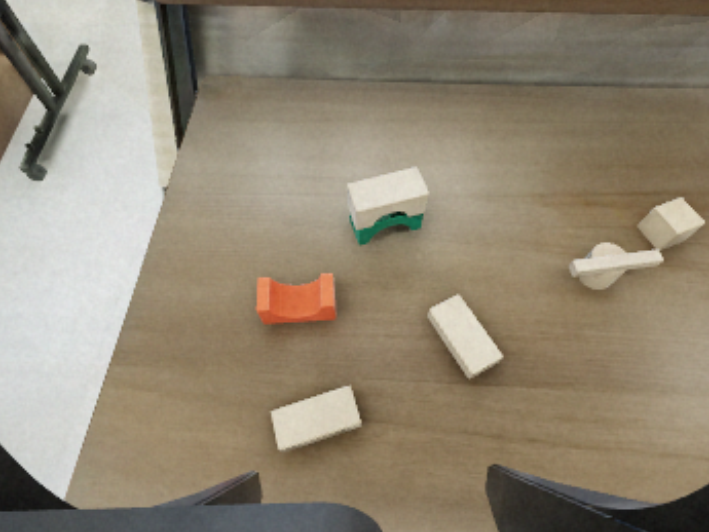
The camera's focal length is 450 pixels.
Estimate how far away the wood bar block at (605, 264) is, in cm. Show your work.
Real size ≈ 7.3 cm
Opposite edges: (569, 269), (661, 257)
Apparent size = √((661 - 569)² + (269 - 257)²) = 93 px
Distance = focal length × real size / apparent size = 450 × 7.3 / 93 = 35.3 cm
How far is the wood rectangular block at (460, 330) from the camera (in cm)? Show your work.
Real size ≈ 6.2 cm
Opposite edges: (441, 302), (486, 369)
Apparent size = √((486 - 441)² + (369 - 302)²) = 81 px
Distance = focal length × real size / apparent size = 450 × 6.2 / 81 = 34.4 cm
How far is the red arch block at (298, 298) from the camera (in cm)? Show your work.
Real size ≈ 6.0 cm
Opposite edges: (257, 301), (334, 296)
Apparent size = √((334 - 257)² + (301 - 296)²) = 77 px
Distance = focal length × real size / apparent size = 450 × 6.0 / 77 = 35.1 cm
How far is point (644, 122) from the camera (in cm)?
47.4
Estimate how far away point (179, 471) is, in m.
0.315
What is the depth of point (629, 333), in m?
0.360
